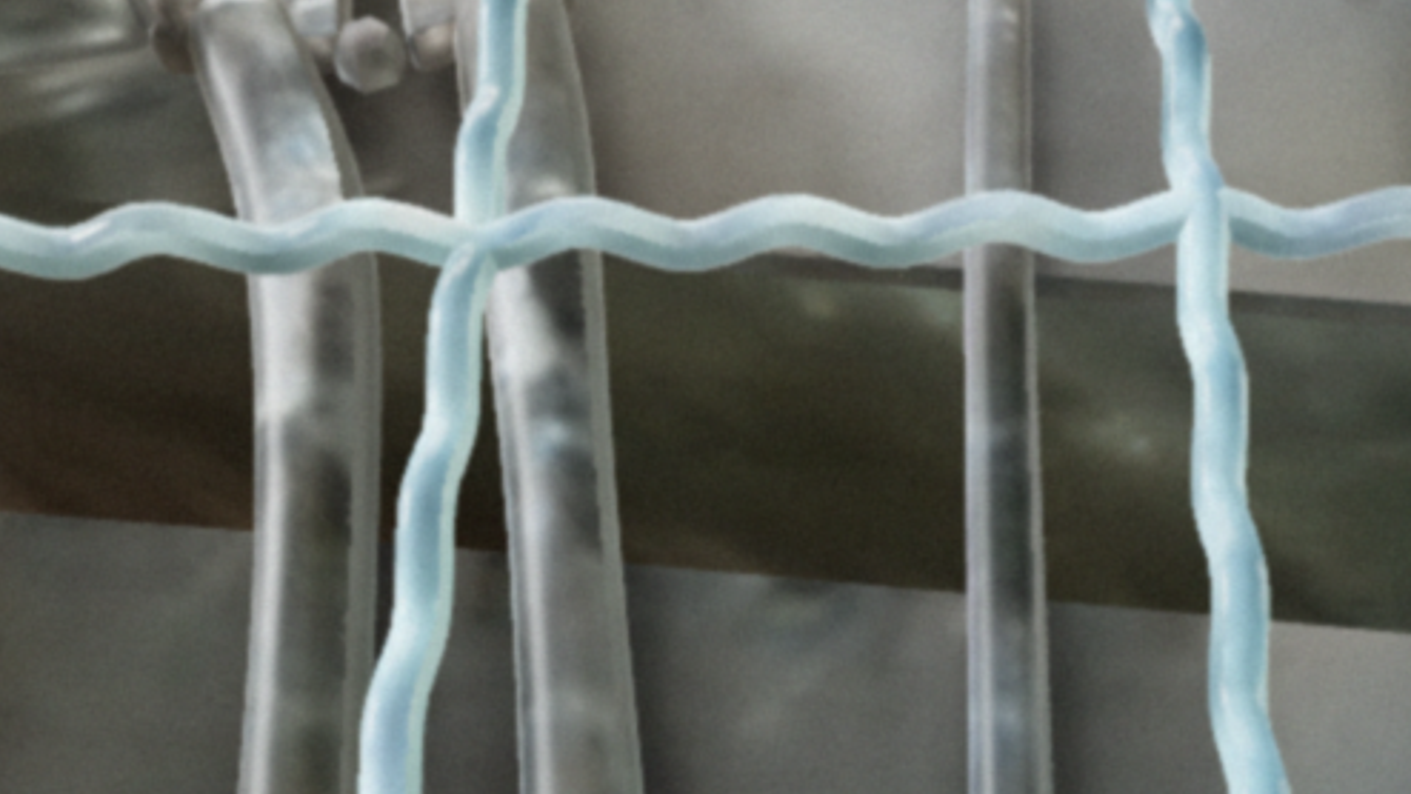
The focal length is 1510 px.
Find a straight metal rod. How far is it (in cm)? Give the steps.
Location: (1006, 446)
Edges: (968, 588), (1045, 588)
Size in pixels = 1045 − 968 = 77 px
Physical size ≈ 1.0 cm
Distance = focal length × physical size ÷ size in pixels = 1510 × 1.0 ÷ 77 = 19.6 cm
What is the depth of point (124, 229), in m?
0.083
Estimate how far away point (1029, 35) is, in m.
0.268
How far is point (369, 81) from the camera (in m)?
0.244
